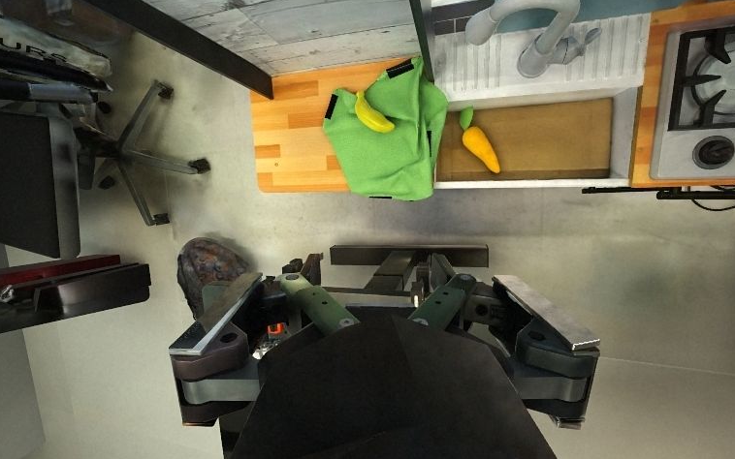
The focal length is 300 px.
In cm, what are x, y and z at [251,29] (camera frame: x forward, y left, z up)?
(46.0, 17.6, 30.4)

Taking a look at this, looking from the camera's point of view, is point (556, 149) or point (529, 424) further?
point (556, 149)

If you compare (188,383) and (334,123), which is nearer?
(188,383)

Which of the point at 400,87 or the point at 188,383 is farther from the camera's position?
the point at 400,87

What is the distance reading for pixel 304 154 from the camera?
65.6cm

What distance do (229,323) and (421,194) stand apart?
1.687 ft

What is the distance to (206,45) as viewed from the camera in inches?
18.68

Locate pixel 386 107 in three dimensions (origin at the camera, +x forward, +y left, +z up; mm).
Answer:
(576, -35, 231)

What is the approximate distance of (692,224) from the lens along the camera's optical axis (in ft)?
3.13

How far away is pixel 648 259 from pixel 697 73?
0.77 meters

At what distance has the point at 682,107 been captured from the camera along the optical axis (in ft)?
1.52

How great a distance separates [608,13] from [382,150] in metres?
0.39

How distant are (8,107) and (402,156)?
1.36 metres

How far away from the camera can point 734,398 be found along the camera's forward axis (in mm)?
1001

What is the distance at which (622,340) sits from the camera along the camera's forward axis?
1063 mm

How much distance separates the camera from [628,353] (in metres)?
1.06

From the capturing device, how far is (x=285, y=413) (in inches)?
2.35
